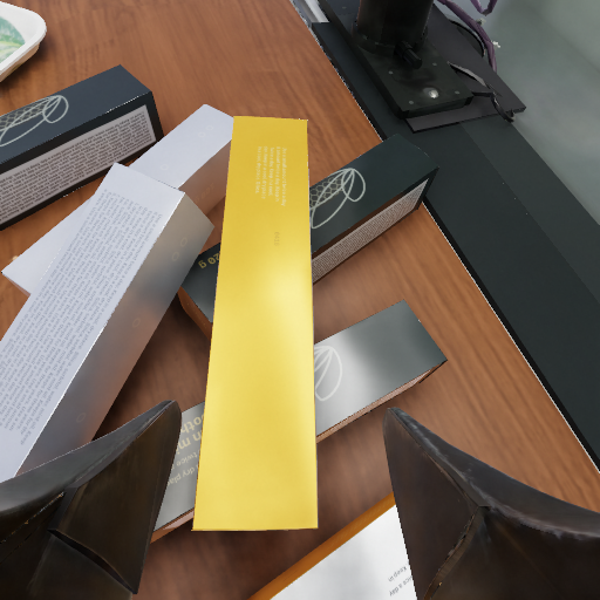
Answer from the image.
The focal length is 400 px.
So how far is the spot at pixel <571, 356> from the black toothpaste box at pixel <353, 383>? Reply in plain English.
A straight line from the spot at pixel <571, 356> to the black toothpaste box at pixel <353, 383> would be 15.5 cm long.
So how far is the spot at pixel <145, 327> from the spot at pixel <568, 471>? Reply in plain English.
A straight line from the spot at pixel <145, 327> to the spot at pixel <568, 471> would be 24.1 cm long.
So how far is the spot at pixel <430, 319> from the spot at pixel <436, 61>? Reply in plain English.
A straight line from the spot at pixel <430, 319> to the spot at pixel <436, 61> would be 25.2 cm long.
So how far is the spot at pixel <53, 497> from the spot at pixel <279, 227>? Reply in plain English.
A straight line from the spot at pixel <53, 497> to the spot at pixel <279, 227> would be 12.7 cm long.
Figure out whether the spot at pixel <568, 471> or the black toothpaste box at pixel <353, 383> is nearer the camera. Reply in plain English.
Weighing the black toothpaste box at pixel <353, 383> against the spot at pixel <568, 471> for camera distance, the nearer is the black toothpaste box at pixel <353, 383>.
